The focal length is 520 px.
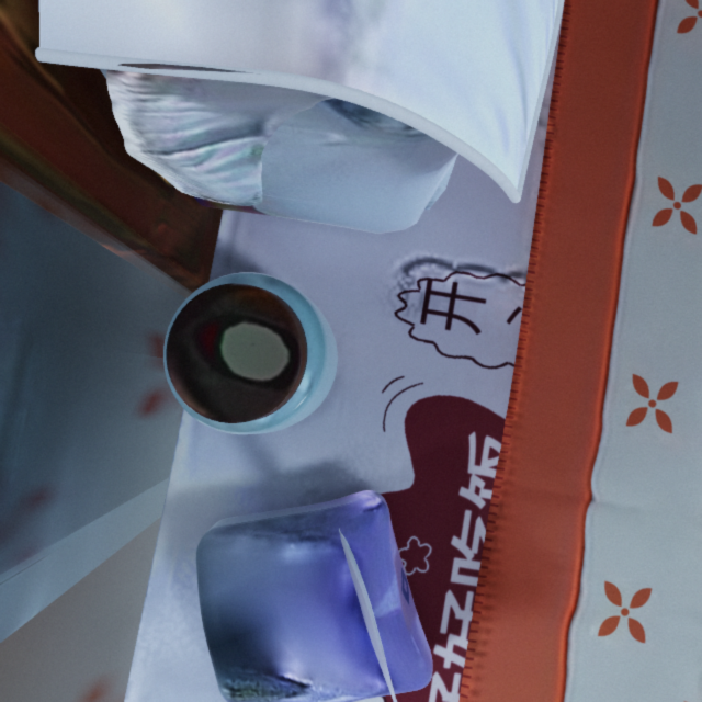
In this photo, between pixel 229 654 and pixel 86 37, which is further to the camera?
pixel 229 654

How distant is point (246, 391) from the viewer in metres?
0.297

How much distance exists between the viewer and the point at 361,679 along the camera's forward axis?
360mm

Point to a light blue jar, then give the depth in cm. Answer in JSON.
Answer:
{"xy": [262, 341], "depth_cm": 30.0}

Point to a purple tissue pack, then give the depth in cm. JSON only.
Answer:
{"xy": [265, 597], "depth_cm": 35.9}

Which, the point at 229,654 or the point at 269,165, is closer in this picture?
the point at 269,165

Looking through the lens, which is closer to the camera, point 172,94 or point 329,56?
point 329,56

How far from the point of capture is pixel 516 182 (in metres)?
0.225

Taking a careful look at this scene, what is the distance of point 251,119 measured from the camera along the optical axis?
9.03 inches

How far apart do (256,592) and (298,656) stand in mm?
53

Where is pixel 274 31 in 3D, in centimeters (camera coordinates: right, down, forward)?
(-2.4, -9.9, 16.1)

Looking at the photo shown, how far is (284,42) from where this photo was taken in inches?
6.35

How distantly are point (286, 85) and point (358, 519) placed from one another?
0.972ft

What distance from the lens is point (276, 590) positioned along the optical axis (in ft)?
1.182

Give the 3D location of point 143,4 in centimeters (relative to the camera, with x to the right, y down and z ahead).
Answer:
(-6.7, -11.1, 16.7)

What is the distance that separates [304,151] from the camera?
0.274 metres

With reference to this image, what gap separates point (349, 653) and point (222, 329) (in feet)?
0.783

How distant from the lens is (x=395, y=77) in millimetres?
166

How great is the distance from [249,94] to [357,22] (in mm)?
49
